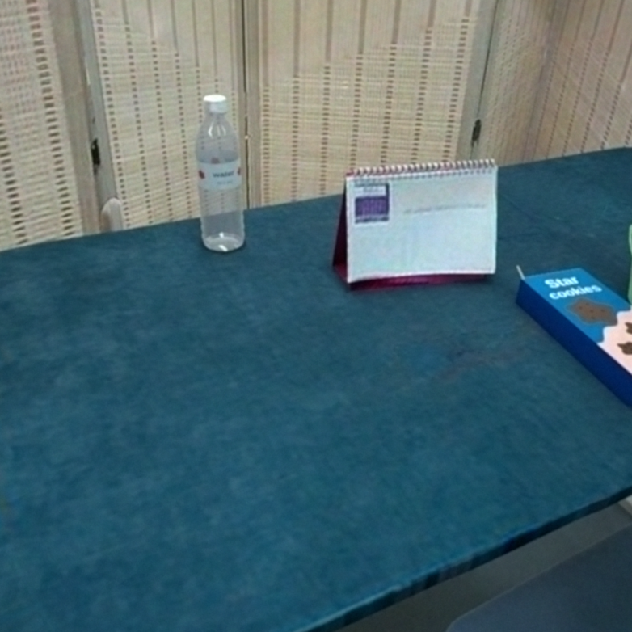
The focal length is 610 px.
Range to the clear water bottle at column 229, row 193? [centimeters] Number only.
86.1
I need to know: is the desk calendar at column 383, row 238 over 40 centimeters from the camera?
Yep.
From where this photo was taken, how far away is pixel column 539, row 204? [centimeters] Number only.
110.3
